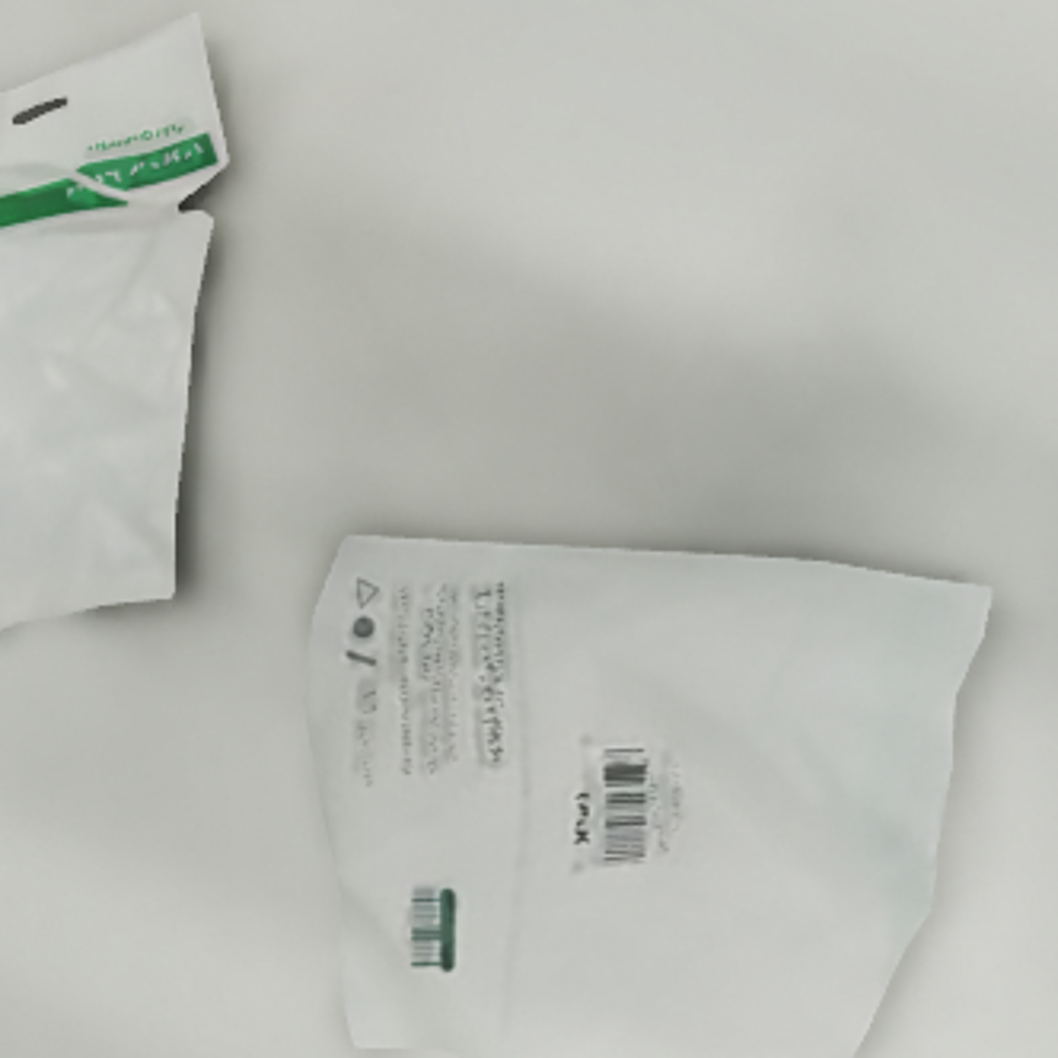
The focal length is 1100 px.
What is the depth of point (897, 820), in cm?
30.4
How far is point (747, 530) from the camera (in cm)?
31.8
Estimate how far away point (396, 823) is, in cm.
32.3
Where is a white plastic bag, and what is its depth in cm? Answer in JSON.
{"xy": [597, 865], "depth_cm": 31.1}
